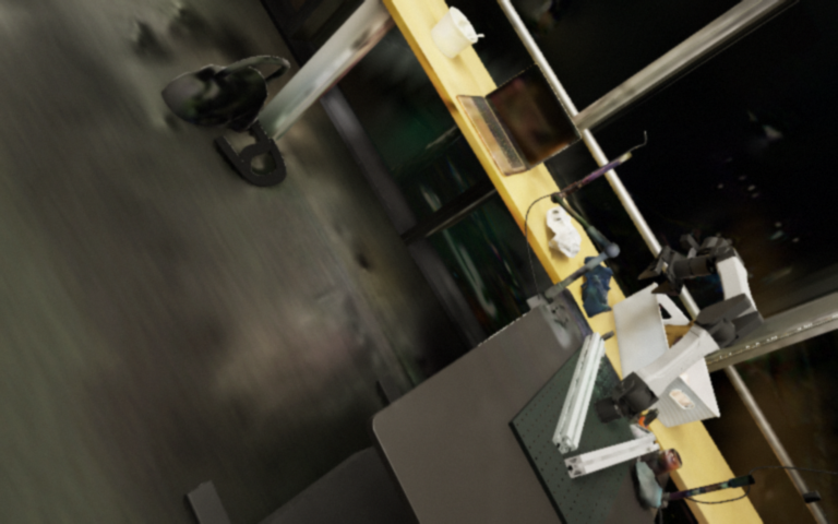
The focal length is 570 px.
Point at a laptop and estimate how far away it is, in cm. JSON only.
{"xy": [515, 140], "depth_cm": 195.2}
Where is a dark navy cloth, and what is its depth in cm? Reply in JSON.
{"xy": [596, 282], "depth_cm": 178.8}
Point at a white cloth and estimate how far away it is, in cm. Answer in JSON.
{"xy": [564, 245], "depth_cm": 172.9}
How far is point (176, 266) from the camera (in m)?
1.653
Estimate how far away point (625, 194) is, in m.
2.094
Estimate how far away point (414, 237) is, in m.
2.548
